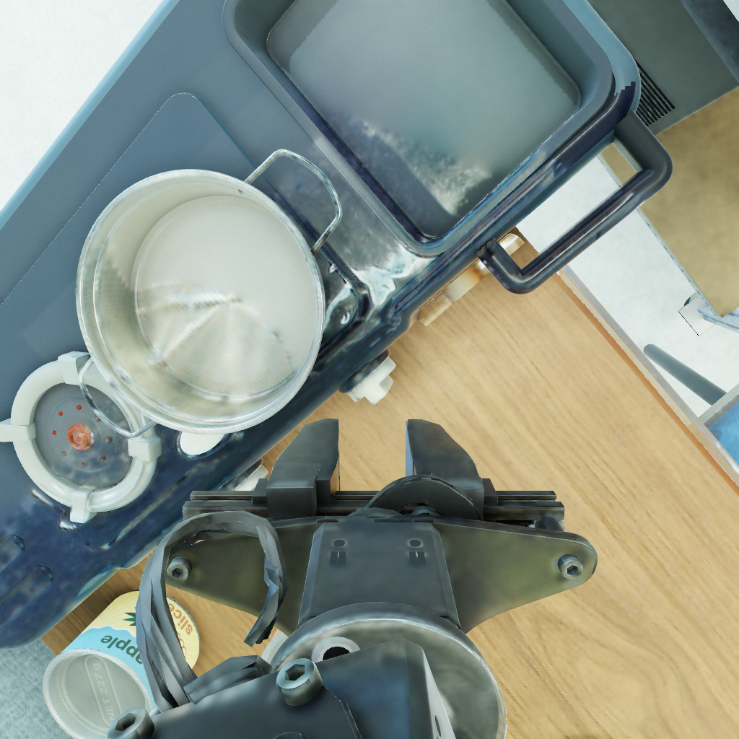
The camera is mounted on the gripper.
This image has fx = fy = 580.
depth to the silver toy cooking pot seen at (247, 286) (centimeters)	24.3
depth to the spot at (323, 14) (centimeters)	25.6
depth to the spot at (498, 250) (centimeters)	23.6
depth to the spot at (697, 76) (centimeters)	48.3
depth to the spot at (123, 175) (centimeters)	25.5
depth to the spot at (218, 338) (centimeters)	25.0
